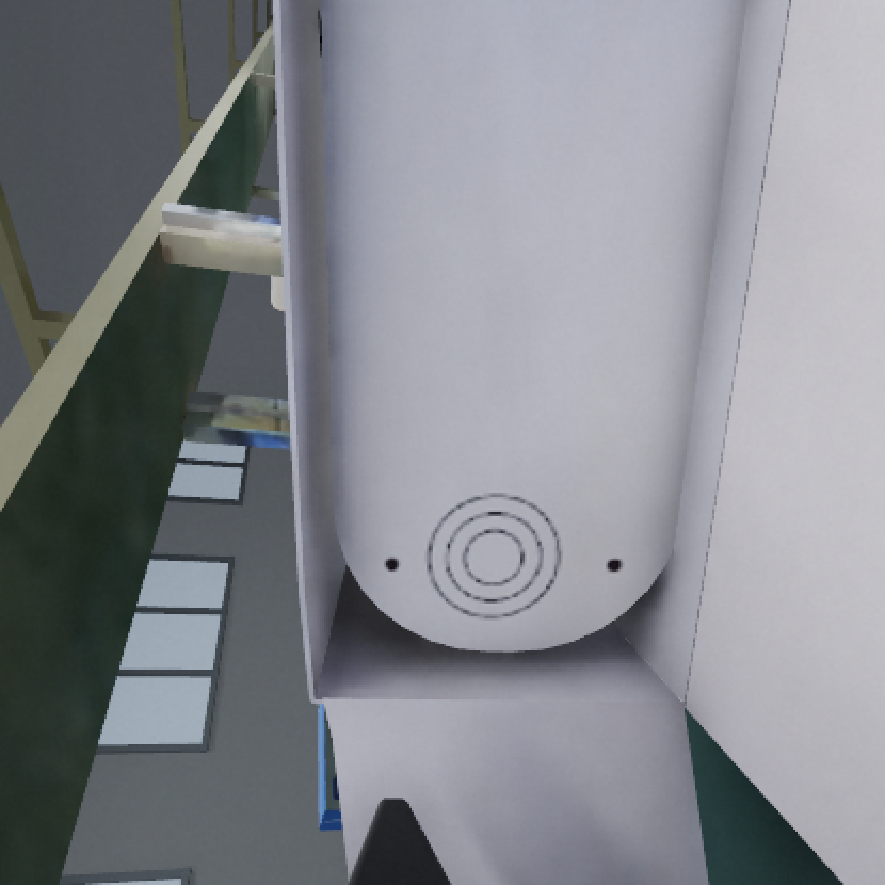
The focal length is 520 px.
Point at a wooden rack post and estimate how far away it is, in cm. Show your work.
Location: (222, 244)
Edge pixels: (219, 268), (226, 211)
Span in the image = √((226 - 219)² + (268 - 211)²) = 57 px
Real span ≈ 7.1 cm
Depth = focal length × real span / span in the image = 520 × 7.1 / 57 = 64.8 cm
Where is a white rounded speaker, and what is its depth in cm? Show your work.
Location: (457, 274)
Edge pixels: (328, 319), (703, 319)
Span in the image = 703 - 328 = 375 px
Real span ≈ 7.6 cm
Depth = focal length × real span / span in the image = 520 × 7.6 / 375 = 10.5 cm
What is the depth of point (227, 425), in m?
0.870
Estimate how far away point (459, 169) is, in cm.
10.1
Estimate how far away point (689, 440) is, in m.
0.111
